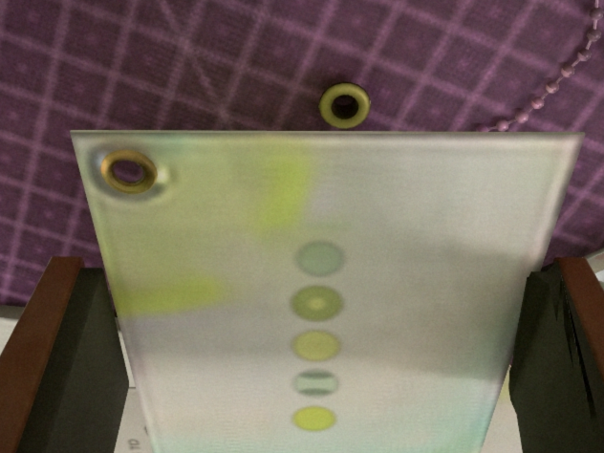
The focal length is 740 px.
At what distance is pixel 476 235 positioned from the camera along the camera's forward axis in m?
0.096

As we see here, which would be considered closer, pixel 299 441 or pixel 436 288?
pixel 436 288

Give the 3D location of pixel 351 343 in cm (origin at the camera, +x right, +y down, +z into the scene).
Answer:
(0.7, 1.8, 11.2)

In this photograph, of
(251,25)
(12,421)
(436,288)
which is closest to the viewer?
(12,421)

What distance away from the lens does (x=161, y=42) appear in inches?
4.97

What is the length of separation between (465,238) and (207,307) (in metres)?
0.037

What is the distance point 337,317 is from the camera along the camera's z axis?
10.7 cm

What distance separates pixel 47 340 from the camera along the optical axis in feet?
0.295

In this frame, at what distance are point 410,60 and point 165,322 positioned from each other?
0.061 meters

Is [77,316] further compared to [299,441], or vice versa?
[299,441]

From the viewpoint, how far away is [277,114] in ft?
0.441

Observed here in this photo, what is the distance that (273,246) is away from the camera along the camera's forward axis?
98 mm

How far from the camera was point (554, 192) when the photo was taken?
91 mm

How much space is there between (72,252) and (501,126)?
0.294ft

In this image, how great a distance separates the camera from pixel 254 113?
0.441ft

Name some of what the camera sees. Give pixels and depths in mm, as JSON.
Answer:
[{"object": "small yellow eyelet", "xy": [337, 120], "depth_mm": 130}, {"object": "ball chain", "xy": [596, 10], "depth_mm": 120}, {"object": "thin rectangular sheet", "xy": [321, 334], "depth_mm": 110}]

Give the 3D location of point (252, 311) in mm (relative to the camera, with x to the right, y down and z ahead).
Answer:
(-7, 12, 107)
